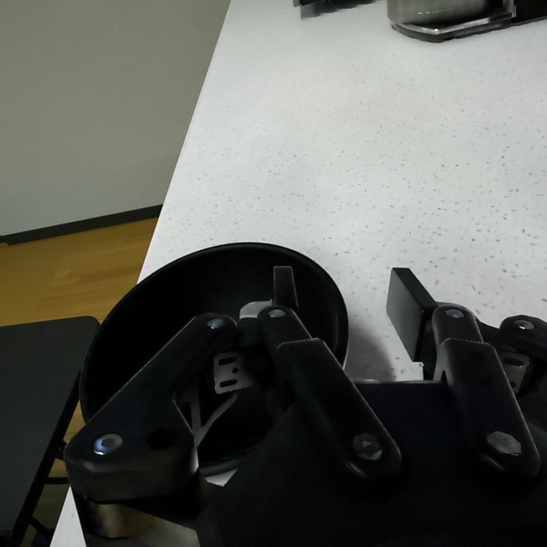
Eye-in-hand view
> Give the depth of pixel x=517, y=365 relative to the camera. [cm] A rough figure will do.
12
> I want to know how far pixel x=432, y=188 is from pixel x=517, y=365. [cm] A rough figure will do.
22
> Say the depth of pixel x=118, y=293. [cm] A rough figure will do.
168
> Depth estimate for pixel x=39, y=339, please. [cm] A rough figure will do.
41
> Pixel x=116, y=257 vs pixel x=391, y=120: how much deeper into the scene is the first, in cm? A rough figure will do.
146
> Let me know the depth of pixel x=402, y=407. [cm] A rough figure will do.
9
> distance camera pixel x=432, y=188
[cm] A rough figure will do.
32
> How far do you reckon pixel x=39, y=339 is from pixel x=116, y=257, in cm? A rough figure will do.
154
